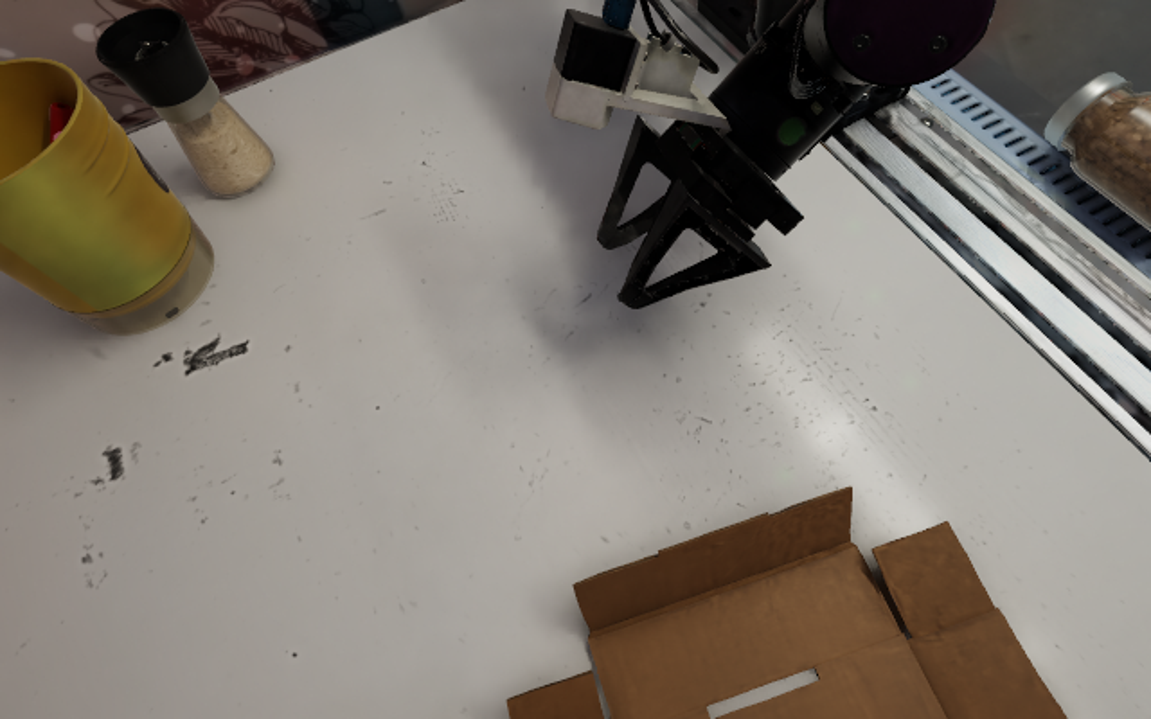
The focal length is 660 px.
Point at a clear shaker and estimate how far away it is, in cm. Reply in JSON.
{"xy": [227, 144], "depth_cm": 51.2}
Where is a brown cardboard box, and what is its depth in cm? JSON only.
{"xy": [749, 597], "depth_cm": 35.5}
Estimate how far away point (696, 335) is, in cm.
44.2
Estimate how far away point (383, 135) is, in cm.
56.7
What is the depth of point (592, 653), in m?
0.35
